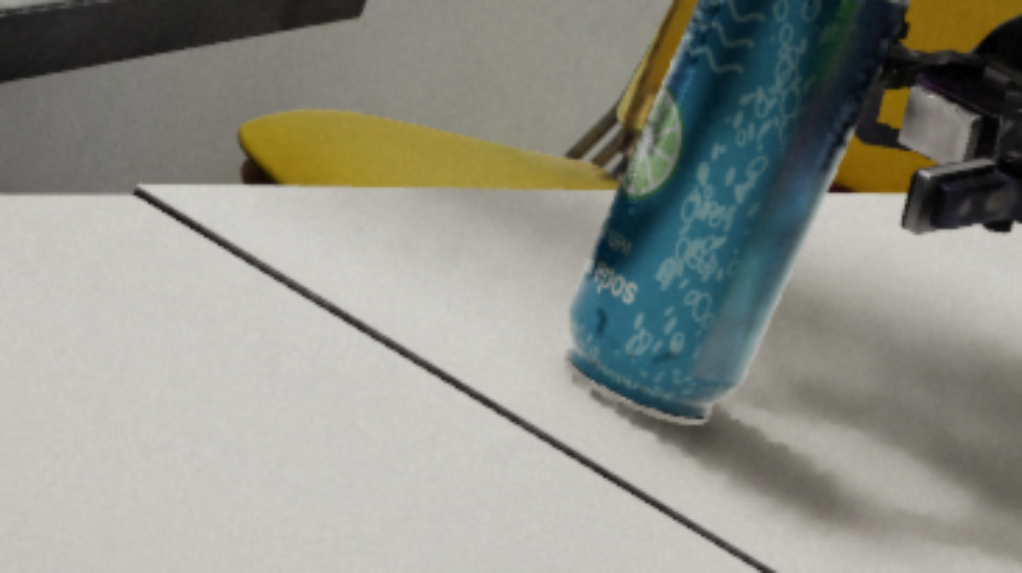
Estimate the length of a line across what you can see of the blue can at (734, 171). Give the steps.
Physical span ~ 6.5 cm
Endpoints: (642, 131), (820, 208)
Span in the image = sqrt((820 - 642)**2 + (208 - 131)**2) = 194 px
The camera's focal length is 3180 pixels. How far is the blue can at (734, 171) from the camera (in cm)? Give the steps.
Distance = focal length * physical span / span in the image = 3180 * 6.5 / 194 = 106.5 cm
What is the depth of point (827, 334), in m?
1.290
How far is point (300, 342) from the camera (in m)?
0.989
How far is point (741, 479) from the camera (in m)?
1.052
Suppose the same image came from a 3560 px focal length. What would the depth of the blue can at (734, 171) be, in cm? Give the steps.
Distance = focal length * physical span / span in the image = 3560 * 6.5 / 194 = 119.3 cm
